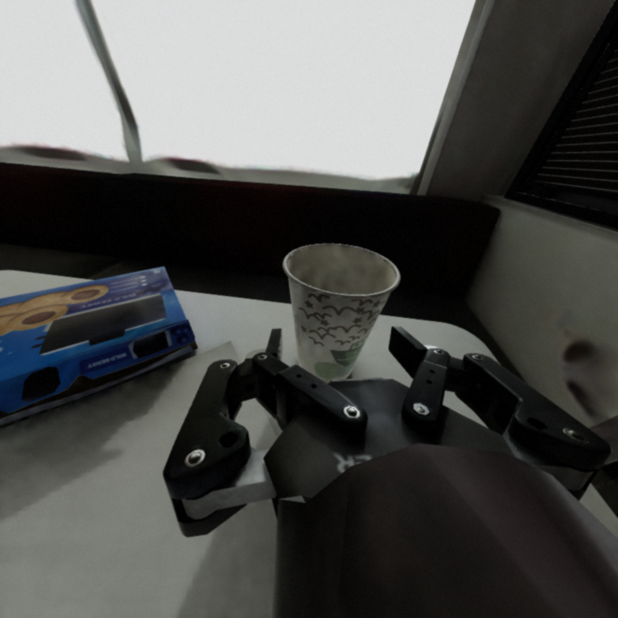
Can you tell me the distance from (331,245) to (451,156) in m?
0.899

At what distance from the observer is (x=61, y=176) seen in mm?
811

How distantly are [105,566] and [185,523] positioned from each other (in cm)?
11.0

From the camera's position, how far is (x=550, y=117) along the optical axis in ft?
2.005

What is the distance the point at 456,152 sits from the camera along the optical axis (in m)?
0.742

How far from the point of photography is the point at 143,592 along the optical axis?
0.102 m

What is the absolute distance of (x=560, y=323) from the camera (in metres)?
0.474

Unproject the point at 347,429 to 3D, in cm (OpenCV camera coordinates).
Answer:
(1.3, 4.0, 6.8)

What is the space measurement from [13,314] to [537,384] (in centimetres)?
91.9

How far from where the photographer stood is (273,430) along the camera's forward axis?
165mm

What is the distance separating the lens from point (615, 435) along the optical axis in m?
0.402

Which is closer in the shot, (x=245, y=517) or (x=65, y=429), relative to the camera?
(x=245, y=517)

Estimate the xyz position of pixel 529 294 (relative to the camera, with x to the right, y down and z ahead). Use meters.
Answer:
(0.598, -0.038, 0.556)

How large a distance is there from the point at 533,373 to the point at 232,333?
72.3 cm

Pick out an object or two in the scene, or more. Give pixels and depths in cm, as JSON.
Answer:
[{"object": "paper coffee cup", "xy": [335, 338], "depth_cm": 15.3}, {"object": "blue snack box", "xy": [134, 315], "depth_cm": 20.5}]

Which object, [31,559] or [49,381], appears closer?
[31,559]

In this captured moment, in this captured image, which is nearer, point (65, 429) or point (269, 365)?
point (269, 365)

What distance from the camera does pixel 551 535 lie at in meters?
0.029
